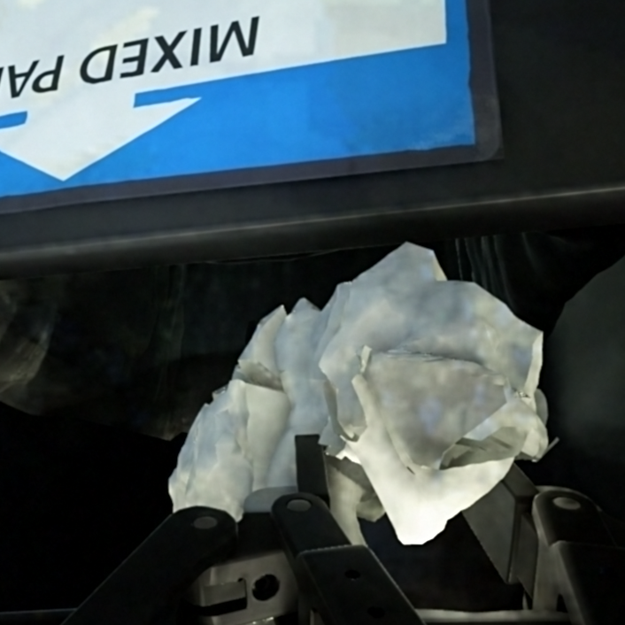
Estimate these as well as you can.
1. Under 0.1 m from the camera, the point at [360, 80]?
no
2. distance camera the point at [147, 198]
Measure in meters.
0.208 m from the camera.
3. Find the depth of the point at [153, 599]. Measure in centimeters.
Depth: 8.9 cm.
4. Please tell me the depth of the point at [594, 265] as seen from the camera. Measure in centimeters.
Roughly 28.5 cm.
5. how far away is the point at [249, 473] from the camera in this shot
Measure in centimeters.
Depth: 17.1 cm.
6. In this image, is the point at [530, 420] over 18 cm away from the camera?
no
